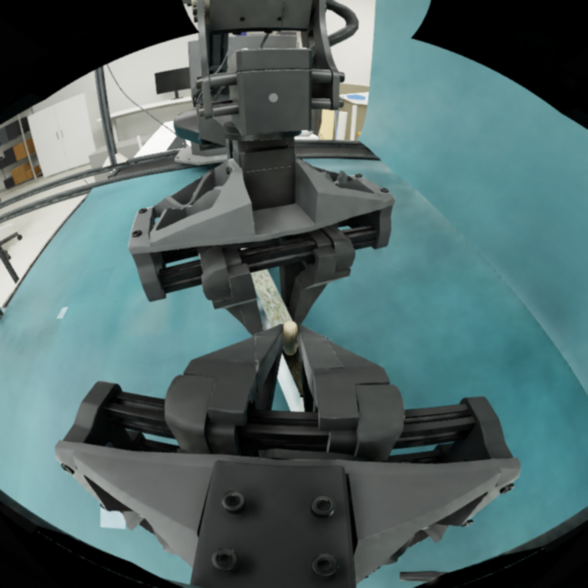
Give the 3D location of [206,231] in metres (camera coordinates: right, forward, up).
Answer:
(-0.039, 0.120, 0.028)

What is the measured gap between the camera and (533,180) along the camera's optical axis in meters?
0.254

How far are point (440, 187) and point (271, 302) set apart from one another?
0.421 metres

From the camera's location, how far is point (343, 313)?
270mm

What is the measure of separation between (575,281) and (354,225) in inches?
11.08

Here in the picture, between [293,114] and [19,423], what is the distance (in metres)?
0.323

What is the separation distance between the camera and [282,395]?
20.8cm

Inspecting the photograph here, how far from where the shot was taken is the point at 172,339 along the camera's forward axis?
243mm

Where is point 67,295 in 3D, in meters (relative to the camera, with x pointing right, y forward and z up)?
(-0.284, 0.280, -0.001)

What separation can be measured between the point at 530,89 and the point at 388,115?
737 mm

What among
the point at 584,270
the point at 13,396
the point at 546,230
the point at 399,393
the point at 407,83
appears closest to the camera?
the point at 399,393

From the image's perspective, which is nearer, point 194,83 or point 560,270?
point 560,270

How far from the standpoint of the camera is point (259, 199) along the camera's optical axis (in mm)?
139

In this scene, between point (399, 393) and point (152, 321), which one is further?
point (152, 321)

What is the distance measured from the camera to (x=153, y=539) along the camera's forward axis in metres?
0.120

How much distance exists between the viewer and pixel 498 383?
0.208 metres

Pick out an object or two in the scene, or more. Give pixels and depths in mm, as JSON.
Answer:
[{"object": "light wooden rod", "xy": [289, 343], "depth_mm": 162}]

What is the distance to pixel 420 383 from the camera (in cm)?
21.4
